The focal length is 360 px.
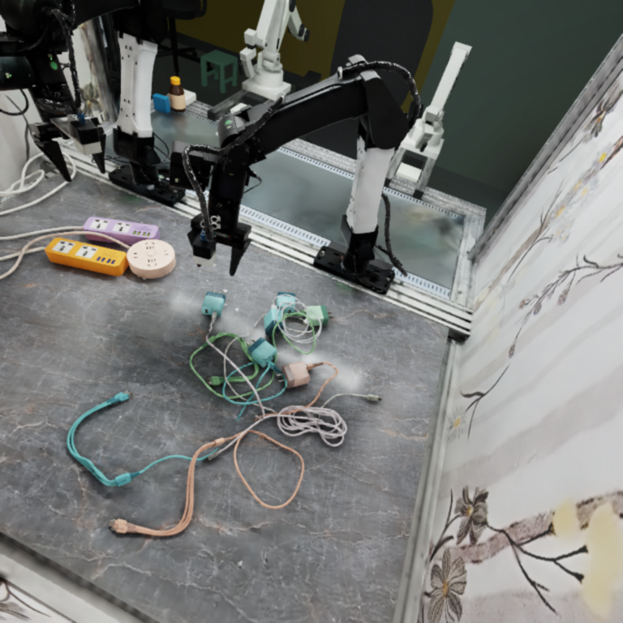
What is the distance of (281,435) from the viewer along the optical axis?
2.137 ft

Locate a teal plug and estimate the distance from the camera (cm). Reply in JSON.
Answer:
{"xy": [213, 300], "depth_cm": 77.9}

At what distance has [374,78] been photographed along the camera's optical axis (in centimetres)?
53.5

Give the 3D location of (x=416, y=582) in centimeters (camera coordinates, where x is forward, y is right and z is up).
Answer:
(57.6, 16.6, -42.8)

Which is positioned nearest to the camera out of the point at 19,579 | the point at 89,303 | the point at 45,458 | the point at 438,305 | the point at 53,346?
the point at 19,579

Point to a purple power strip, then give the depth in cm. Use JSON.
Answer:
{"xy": [115, 228], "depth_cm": 85.4}

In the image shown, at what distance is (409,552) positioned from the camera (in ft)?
1.970

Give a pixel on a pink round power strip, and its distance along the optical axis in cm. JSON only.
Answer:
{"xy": [146, 265], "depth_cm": 80.2}

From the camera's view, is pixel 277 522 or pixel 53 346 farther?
pixel 53 346

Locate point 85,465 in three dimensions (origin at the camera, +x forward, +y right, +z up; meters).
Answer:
(0.561, -0.348, -0.237)

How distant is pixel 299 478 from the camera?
2.007 ft

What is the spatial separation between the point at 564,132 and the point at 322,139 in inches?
55.03

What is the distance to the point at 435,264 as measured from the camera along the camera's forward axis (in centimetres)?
101.9

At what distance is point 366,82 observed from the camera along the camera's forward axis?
1.762 feet

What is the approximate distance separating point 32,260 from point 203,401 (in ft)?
1.668

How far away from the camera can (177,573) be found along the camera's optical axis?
1.659 feet

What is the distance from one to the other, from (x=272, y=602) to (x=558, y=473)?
1.346 ft

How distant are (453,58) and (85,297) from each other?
1.241 metres

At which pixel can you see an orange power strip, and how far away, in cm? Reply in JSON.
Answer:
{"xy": [99, 255], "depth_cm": 79.4}

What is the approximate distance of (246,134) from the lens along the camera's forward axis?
0.561m

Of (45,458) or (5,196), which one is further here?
(5,196)
